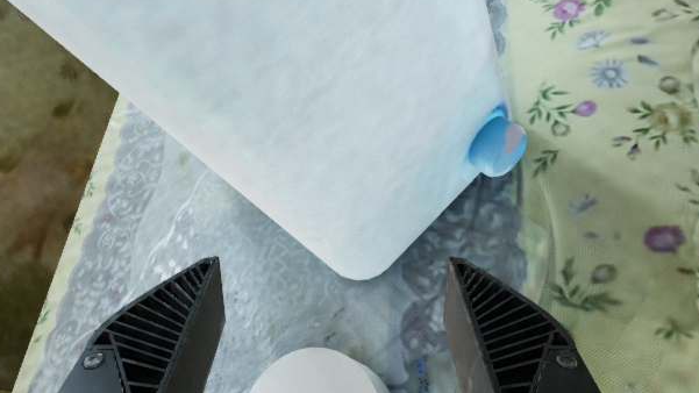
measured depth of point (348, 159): 266 millimeters
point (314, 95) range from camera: 228 millimeters
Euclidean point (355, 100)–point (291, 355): 174 millimeters
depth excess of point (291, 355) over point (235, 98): 126 millimeters
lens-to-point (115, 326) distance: 136 millimeters
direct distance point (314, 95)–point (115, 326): 130 millimeters
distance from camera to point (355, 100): 245 millimeters
